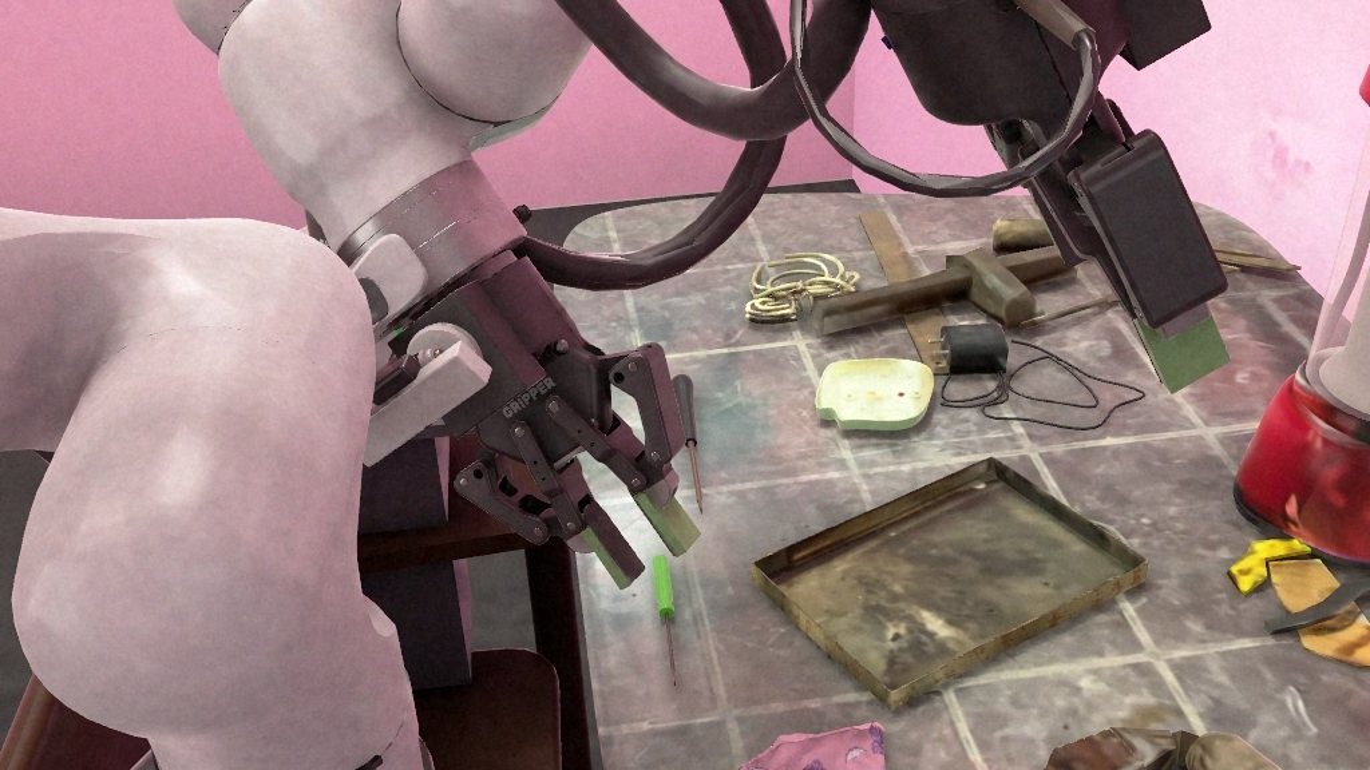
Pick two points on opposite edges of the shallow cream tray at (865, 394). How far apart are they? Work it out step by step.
True size ~ 9.5 cm
Endpoints: (816, 394), (930, 394)
Size in pixels = 930 - 816 = 114 px
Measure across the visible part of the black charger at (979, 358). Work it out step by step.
True size ~ 5.3 cm
Endpoints: (946, 366), (1008, 352)
Size in pixels = sqrt((1008 - 946)**2 + (366 - 352)**2) = 64 px
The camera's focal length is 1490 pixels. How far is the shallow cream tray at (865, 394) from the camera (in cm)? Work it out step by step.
Depth = focal length * true size / size in pixels = 1490 * 9.5 / 114 = 124.2 cm
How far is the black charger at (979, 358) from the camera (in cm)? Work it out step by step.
Depth = focal length * true size / size in pixels = 1490 * 5.3 / 64 = 123.4 cm
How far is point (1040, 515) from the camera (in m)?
1.088
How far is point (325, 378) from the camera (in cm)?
57.3
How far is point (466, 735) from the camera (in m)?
1.380
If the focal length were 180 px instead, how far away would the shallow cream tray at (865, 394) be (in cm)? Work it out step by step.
Depth = focal length * true size / size in pixels = 180 * 9.5 / 114 = 15.0 cm
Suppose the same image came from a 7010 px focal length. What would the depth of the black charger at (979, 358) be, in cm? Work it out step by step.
Depth = focal length * true size / size in pixels = 7010 * 5.3 / 64 = 580.5 cm
